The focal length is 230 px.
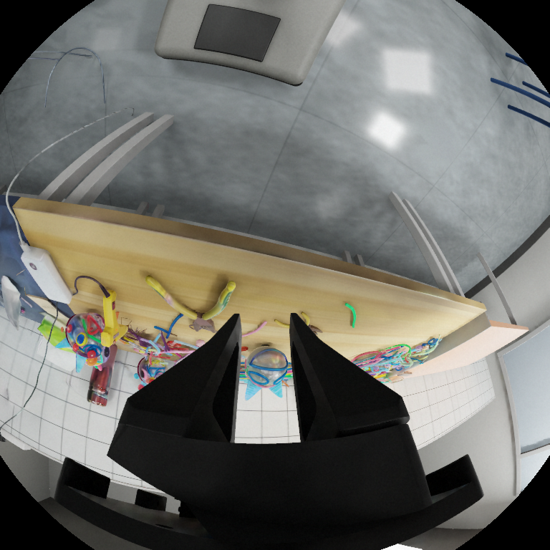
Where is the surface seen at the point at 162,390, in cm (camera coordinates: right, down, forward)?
(-2.9, 3.0, 4.9)

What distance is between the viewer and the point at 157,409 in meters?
0.041

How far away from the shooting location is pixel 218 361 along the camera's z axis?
67 mm

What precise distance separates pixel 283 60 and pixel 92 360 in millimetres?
901

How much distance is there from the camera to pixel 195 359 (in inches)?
2.60

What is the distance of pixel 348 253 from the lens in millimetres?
1327

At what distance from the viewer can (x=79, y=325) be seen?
1.124 feet

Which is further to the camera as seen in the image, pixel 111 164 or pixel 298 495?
pixel 111 164

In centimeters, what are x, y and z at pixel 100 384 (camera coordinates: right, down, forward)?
(-53.0, 33.2, 48.8)

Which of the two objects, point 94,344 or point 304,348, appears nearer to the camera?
point 304,348

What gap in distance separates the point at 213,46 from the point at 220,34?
0.135ft

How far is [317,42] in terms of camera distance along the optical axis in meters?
0.375

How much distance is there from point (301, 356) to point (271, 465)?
1.99 inches

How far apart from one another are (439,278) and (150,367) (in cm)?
100.8

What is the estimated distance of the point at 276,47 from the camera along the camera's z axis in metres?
0.389

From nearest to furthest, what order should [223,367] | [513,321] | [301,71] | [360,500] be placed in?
[360,500], [223,367], [301,71], [513,321]

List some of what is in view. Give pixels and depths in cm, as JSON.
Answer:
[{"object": "white power bank", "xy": [46, 273], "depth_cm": 25.5}, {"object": "yellow hot glue gun", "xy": [109, 298], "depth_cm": 32.7}]

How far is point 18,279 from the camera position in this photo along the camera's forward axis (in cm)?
30.5
